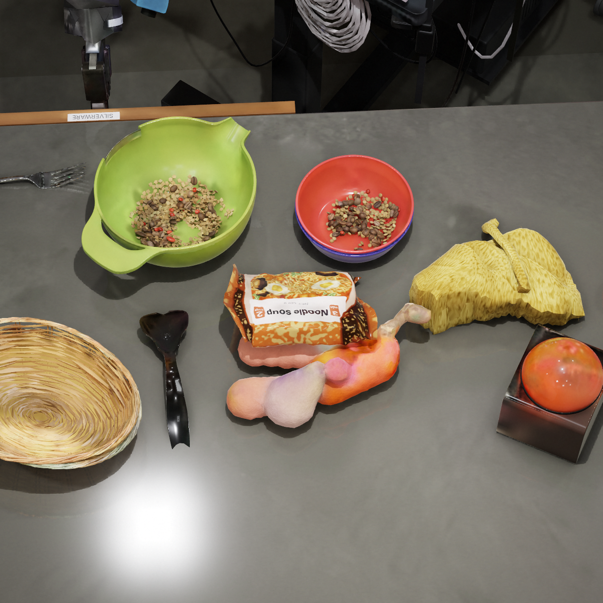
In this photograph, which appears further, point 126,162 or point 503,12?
point 503,12

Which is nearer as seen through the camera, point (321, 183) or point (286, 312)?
point (286, 312)

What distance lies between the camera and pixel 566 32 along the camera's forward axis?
137.05 inches

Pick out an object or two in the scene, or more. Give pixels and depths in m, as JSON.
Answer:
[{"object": "red bowl", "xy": [363, 175], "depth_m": 2.150}, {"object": "yellow bag", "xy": [461, 295], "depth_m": 2.009}, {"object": "green bowl", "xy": [224, 174], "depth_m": 2.145}, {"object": "box", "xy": [564, 391], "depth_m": 1.907}, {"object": "wicker basket", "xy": [85, 425], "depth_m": 1.991}]

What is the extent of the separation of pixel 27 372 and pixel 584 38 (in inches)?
70.49

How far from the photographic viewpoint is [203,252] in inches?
80.10

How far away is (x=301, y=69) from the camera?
289.6cm

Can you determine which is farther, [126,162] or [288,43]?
[288,43]

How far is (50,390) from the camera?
2012 millimetres

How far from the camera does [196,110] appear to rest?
7.513 feet

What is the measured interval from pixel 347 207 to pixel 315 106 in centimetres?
90.1

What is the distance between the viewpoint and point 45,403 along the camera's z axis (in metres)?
2.00

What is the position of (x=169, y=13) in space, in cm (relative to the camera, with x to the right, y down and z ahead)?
(-25.9, -56.3, 349.8)

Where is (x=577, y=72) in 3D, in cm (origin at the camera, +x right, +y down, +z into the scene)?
(53.0, -44.0, 343.0)

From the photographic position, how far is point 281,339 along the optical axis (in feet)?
6.46

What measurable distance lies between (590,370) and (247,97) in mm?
1603

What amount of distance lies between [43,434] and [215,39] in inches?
63.93

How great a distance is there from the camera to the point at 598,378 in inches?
75.69
